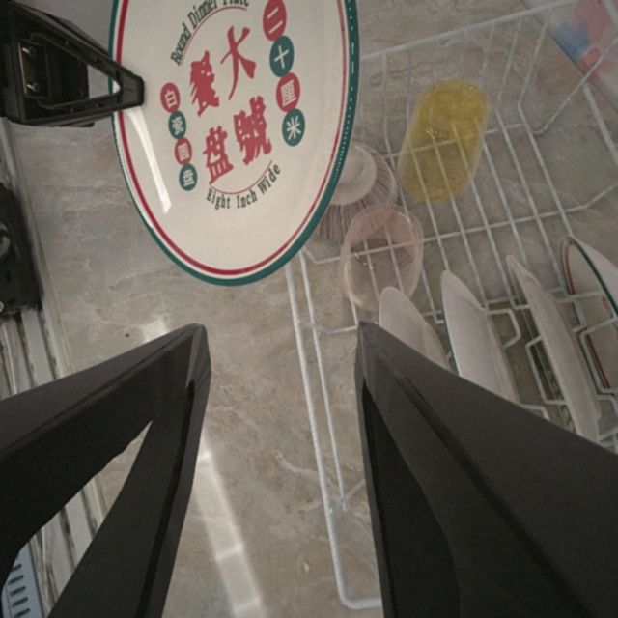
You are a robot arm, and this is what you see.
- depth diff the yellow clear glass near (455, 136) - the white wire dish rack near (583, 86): -5.1 cm.
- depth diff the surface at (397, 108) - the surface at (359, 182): 10.5 cm.
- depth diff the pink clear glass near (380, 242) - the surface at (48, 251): -18.9 cm.
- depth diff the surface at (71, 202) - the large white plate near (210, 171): 28.1 cm.
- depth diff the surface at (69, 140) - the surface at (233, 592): 17.4 cm.
